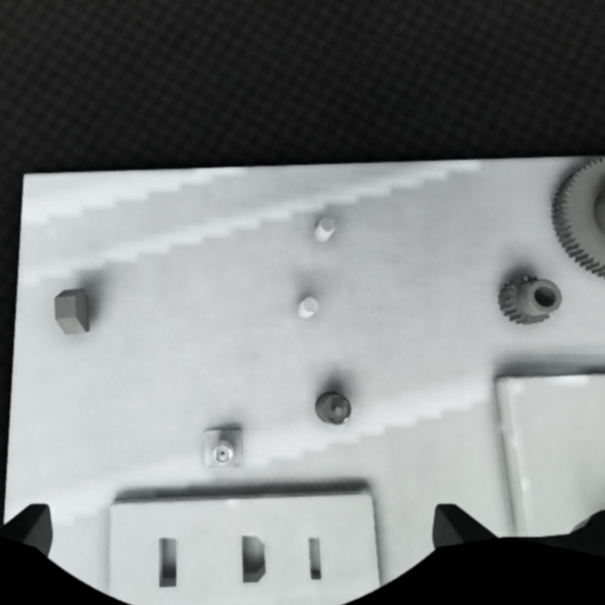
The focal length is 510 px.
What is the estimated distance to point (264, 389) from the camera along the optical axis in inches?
9.86

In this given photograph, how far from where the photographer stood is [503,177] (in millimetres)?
282

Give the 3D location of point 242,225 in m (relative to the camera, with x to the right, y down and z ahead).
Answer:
(-0.032, -0.040, 0.260)

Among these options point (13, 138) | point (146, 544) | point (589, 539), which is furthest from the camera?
point (13, 138)

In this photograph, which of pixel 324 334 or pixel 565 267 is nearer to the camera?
pixel 324 334

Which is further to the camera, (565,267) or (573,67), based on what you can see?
(573,67)

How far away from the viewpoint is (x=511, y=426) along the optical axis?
252mm

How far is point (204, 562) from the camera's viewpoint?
0.230 metres

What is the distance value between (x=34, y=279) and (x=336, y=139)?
175 millimetres

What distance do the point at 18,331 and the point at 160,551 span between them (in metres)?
0.122

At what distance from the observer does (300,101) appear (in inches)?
11.09

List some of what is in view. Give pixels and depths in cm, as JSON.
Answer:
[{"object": "small grey gear", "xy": [525, 292], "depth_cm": 25.3}, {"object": "grey peg", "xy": [69, 312], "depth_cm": 21.8}]

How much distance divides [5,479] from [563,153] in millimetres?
333

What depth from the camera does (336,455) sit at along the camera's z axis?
0.823ft

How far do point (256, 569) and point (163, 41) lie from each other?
27.7 centimetres

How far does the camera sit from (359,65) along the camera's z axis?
0.289m

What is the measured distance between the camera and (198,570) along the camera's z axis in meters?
0.229

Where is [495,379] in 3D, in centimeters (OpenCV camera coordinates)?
(9.0, 3.5, 26.5)
